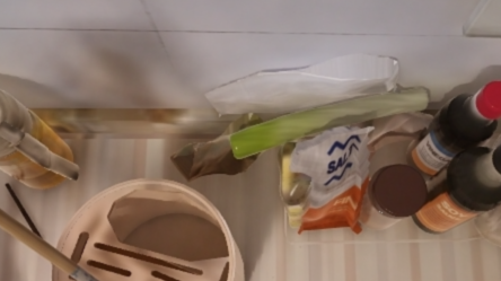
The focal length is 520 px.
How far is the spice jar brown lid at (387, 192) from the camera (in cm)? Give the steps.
Physical span ≈ 6.1 cm
Opposite edges: (376, 171), (401, 219)
Span in pixels = sqrt((401 - 376)^2 + (219 - 171)^2) = 54 px
Depth = focal length * physical span / span in pixels = 520 * 6.1 / 54 = 58.7 cm
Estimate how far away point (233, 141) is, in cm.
53.0
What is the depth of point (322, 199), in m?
0.547
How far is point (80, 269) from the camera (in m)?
0.339
